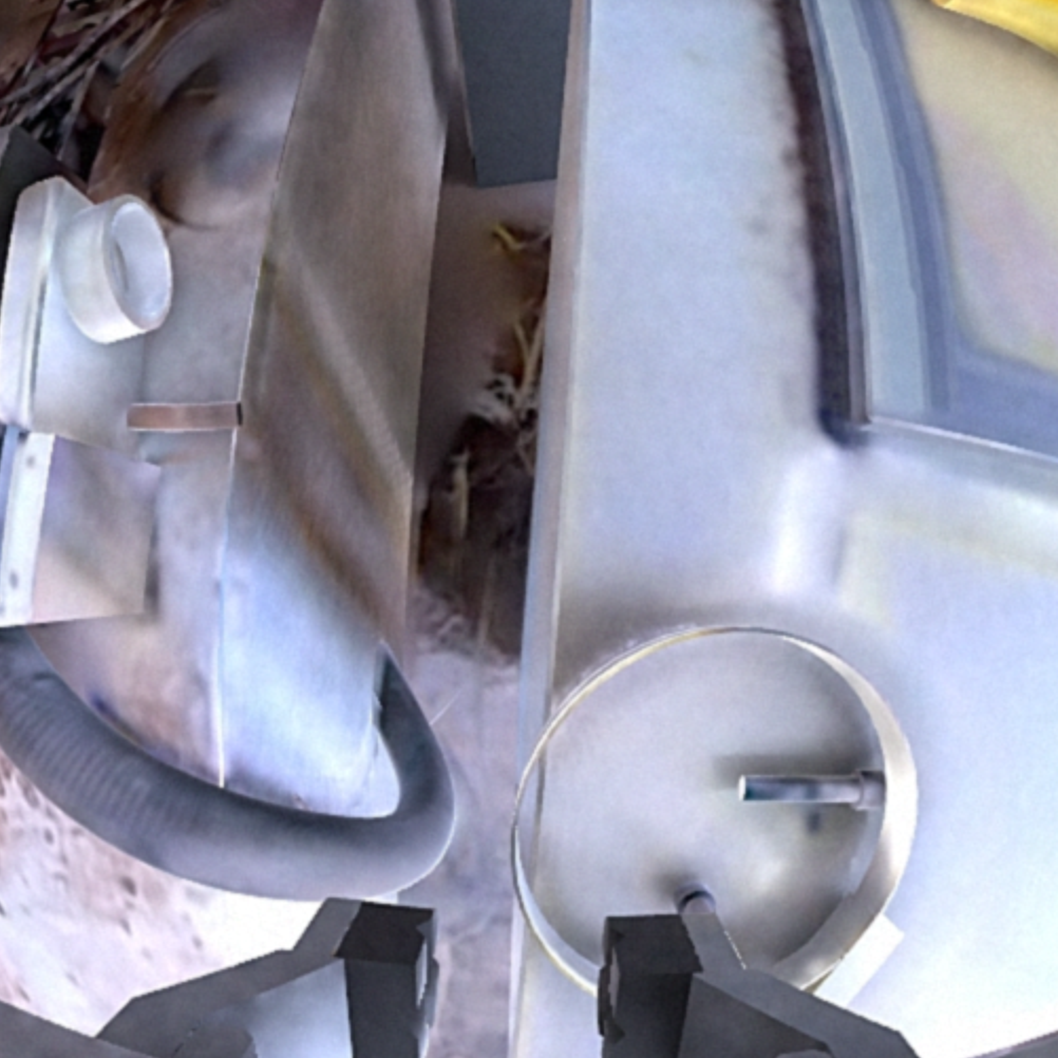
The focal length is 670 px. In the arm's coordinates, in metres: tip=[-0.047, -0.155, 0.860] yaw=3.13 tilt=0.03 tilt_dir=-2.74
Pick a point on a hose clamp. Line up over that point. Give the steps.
Hose clamp: at (835, 953)
Spot straight below the gripper: (521, 618)
Error right in the picture ≈ 0.065 m
Error up in the picture ≈ -0.024 m
Picture right, in the arm's axes = (cos(yaw), sin(yaw)) = (cos(3.13), sin(3.13)) = (-1.000, 0.012)
Picture up, in the arm's axes = (-sin(yaw), cos(yaw)) = (-0.012, -1.000)
Move = error right × picture right + error up × picture up = 0.065 × (-1.000, 0.012) + (-0.024) × (-0.012, -1.000) = (-0.065, 0.025) m
Target = tip + move = (-0.047, -0.155) + (-0.065, 0.025) = (-0.112, -0.130) m
Length of the move = √((-0.065)² + 0.025²) = 0.070 m
Lined up before the move (within 0.02 m)? 0.070 ≥ 0.02, so no
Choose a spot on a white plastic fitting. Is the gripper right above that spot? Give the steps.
White plastic fitting: at (74, 328)
Spot straight below the gripper: (521, 618)
Error right in the picture ≈ -0.212 m
Error up in the picture ≈ 0.164 m
Picture right, in the arm's axes = (cos(yaw), sin(yaw)) = (cos(3.13), sin(3.13)) = (-1.000, 0.012)
Picture up, in the arm's axes = (-sin(yaw), cos(yaw)) = (-0.012, -1.000)
Move = error right × picture right + error up × picture up = -0.212 × (-1.000, 0.012) + 0.164 × (-0.012, -1.000) = (0.210, -0.167) m
Target = tip + move = (-0.047, -0.155) + (0.210, -0.167) = (0.163, -0.322) m
Length of the move = √(0.210² + (-0.167)²) = 0.268 m
Lined up (within 0.02 m)? 0.268 ≥ 0.02, so no
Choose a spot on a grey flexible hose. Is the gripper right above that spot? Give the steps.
Grey flexible hose: at (20, 691)
Spot straight below the gripper: (521, 618)
Error right in the picture ≈ -0.237 m
Error up in the picture ≈ -0.008 m
Picture right, in the arm's axes = (cos(yaw), sin(yaw)) = (cos(3.13), sin(3.13)) = (-1.000, 0.012)
Picture up, in the arm's axes = (-sin(yaw), cos(yaw)) = (-0.012, -1.000)
Move = error right × picture right + error up × picture up = -0.237 × (-1.000, 0.012) + (-0.008) × (-0.012, -1.000) = (0.237, 0.005) m
Target = tip + move = (-0.047, -0.155) + (0.237, 0.005) = (0.190, -0.150) m
Length of the move = √(0.237² + 0.005²) = 0.237 m
Lined up (within 0.02 m)? 0.237 ≥ 0.02, so no
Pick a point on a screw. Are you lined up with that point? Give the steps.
Screw: at (858, 786)
Spot straight below the gripper: (521, 618)
Error right in the picture ≈ 0.067 m
Error up in the picture ≈ 0.012 m, after correcting for the viewing angle (in raw pixels, the point is below the landing spot)
Picture right, in the arm's axes = (cos(yaw), sin(yaw)) = (cos(3.13), sin(3.13)) = (-1.000, 0.012)
Picture up, in the arm's axes = (-sin(yaw), cos(yaw)) = (-0.012, -1.000)
Move = error right × picture right + error up × picture up = 0.067 × (-1.000, 0.012) + 0.012 × (-0.012, -1.000) = (-0.067, -0.011) m
Target = tip + move = (-0.047, -0.155) + (-0.067, -0.011) = (-0.114, -0.166) m
Length of the move = √((-0.067)² + (-0.011)²) = 0.068 m
Lined up (within 0.02 m)? 0.068 ≥ 0.02, so no
